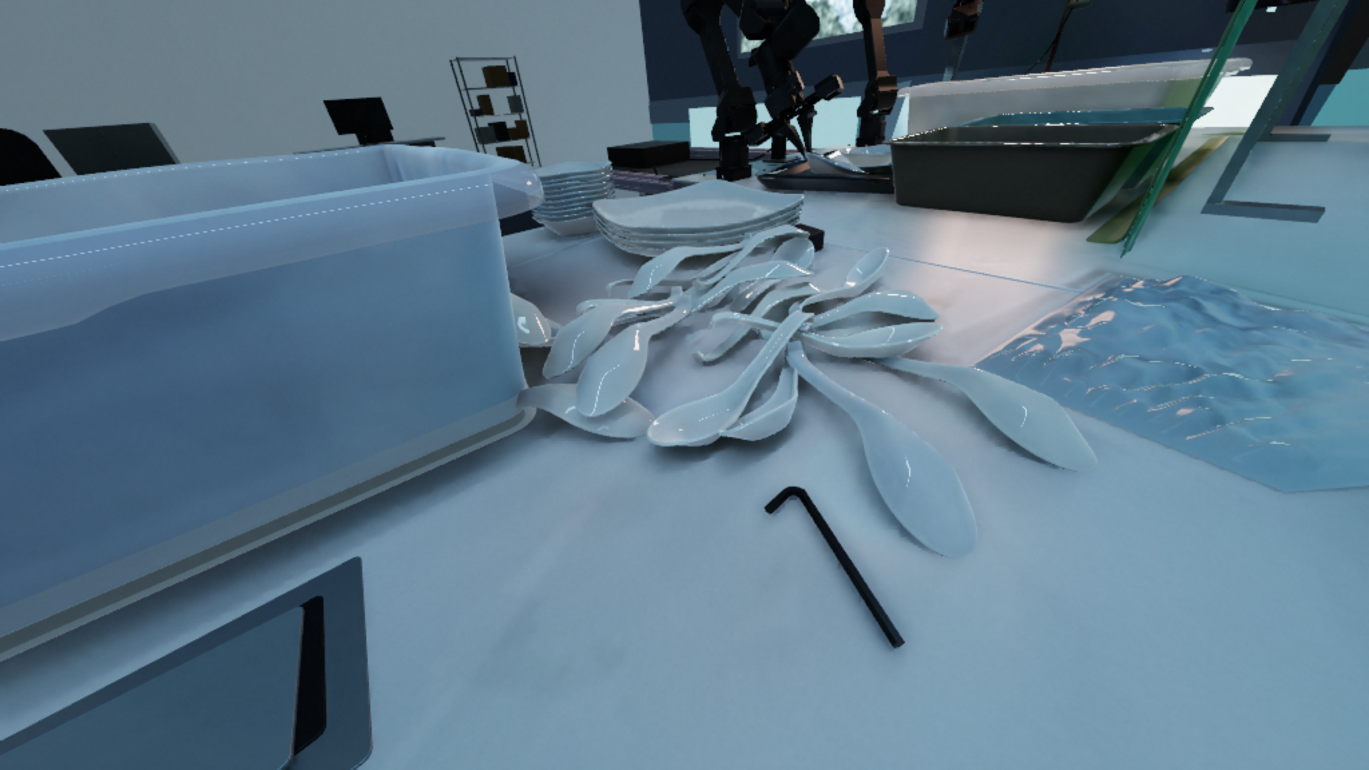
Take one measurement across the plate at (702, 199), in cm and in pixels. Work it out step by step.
Real size: about 26.1 cm
Opposite edges: (607, 221), (799, 193)
Apparent size = sqrt((799 - 607)^2 + (221 - 193)^2) = 194 px
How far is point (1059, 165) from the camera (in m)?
0.511
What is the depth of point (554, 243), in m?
0.654
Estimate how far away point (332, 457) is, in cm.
21.4
